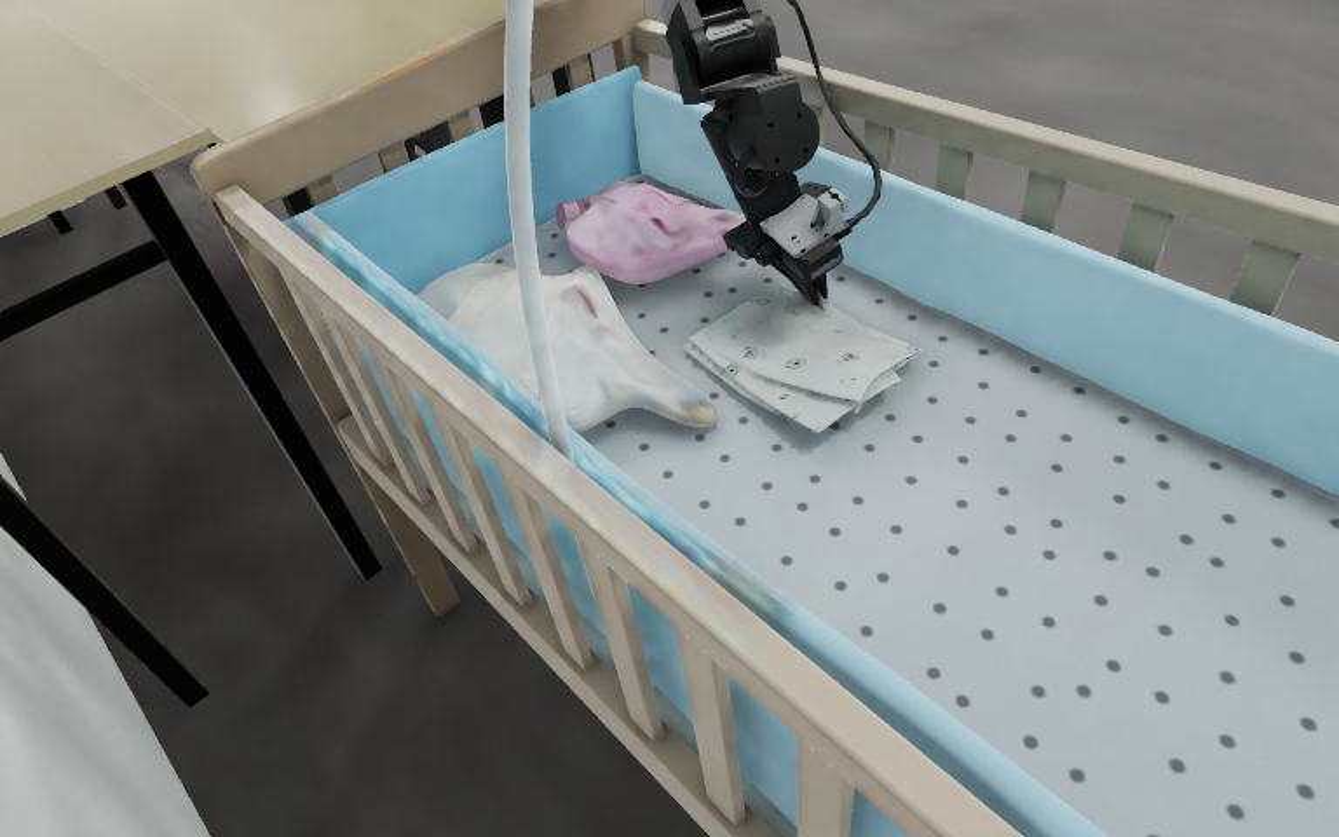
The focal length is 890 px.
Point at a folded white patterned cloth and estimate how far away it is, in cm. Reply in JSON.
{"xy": [795, 358], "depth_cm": 80.8}
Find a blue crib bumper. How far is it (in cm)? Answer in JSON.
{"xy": [1146, 344], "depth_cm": 71.3}
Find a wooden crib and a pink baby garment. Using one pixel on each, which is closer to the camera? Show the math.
Wooden crib: pixel (713, 618), depth ≈ 44.4 cm
Pink baby garment: pixel (679, 234), depth ≈ 94.0 cm
Comparison: 44.4 < 94.0
Closer: wooden crib
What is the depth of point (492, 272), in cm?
94.8
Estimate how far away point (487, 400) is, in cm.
57.7
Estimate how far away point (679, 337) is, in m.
0.882
